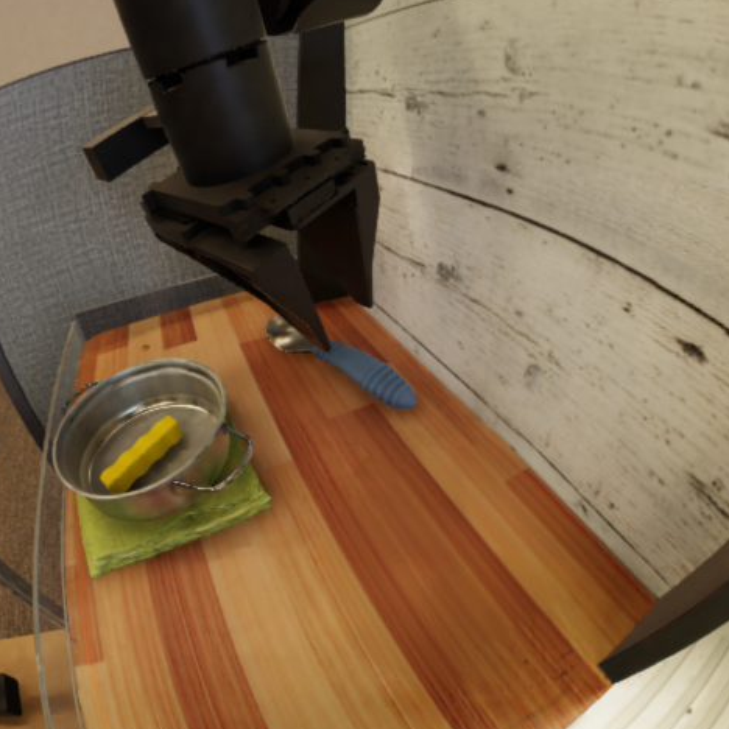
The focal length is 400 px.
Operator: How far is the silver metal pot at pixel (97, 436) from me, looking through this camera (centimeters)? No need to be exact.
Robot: 20cm
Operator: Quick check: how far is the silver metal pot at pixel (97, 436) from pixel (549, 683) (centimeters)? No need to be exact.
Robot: 25cm
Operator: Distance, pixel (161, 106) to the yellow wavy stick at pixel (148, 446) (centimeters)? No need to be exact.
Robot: 16cm
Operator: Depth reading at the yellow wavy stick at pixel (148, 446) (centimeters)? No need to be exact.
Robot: 18cm
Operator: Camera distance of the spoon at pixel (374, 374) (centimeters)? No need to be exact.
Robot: 24cm
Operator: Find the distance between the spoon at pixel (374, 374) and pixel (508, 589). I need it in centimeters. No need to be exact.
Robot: 14cm
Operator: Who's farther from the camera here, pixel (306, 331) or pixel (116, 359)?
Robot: pixel (116, 359)
